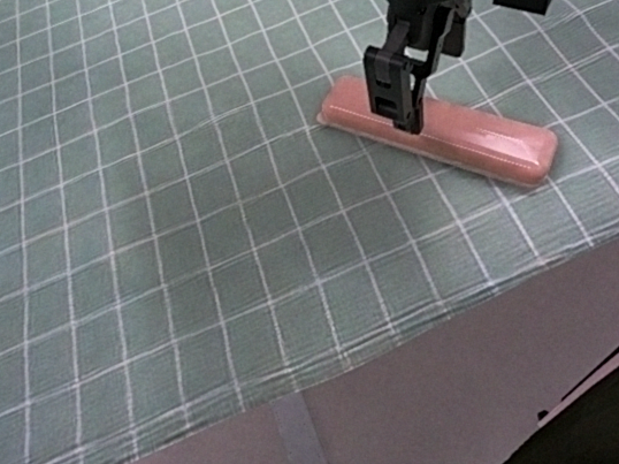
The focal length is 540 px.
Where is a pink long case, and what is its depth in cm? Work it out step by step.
Location: (349, 107)
Endpoints: (431, 153), (446, 102)
Apparent size = √((446 - 431)² + (153 - 102)²) = 53 px
Real size ≈ 4.4 cm
Depth = focal length × real size / apparent size = 540 × 4.4 / 53 = 44.8 cm
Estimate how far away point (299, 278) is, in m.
0.41
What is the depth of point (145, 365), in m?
0.40
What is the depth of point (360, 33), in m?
0.54
